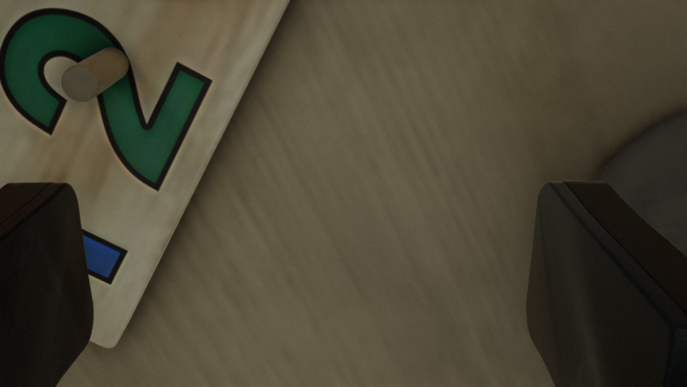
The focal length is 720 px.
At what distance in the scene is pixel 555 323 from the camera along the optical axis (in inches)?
3.21

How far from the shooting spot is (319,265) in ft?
0.60

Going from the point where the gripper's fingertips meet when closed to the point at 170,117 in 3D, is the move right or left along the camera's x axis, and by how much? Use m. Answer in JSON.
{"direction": "left", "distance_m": 0.033}

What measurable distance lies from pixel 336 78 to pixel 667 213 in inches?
3.00

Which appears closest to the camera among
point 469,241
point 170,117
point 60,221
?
point 60,221

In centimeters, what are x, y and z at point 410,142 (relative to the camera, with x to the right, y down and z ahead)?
(1.6, -1.2, 17.1)

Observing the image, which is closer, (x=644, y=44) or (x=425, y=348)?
(x=644, y=44)

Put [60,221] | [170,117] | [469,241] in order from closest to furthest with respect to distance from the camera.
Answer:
[60,221], [170,117], [469,241]

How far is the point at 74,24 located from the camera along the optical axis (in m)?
0.15

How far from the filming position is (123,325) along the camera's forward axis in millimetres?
174

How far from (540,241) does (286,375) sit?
0.12m

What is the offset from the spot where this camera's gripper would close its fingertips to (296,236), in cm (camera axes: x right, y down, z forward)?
(-0.8, 0.5, 8.4)

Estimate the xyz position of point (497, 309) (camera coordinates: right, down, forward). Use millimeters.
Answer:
(40, 30, 187)

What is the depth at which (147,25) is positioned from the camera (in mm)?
149

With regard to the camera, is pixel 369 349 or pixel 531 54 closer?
pixel 531 54

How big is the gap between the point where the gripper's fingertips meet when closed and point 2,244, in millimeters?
39

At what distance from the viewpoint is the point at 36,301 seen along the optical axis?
76mm

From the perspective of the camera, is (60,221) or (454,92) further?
(454,92)

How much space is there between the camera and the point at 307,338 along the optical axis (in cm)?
19.0

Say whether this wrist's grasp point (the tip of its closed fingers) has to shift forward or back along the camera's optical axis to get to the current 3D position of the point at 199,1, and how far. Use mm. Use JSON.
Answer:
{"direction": "forward", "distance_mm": 52}

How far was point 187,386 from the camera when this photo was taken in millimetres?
195

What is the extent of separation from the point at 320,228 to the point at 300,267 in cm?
1.2

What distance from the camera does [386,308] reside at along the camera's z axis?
18.7 cm

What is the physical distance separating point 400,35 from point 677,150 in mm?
65

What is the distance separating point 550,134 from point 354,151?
4.7cm

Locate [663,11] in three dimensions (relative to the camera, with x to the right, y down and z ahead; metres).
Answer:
(0.072, -0.041, 0.161)

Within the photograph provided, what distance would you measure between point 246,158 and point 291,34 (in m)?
0.03
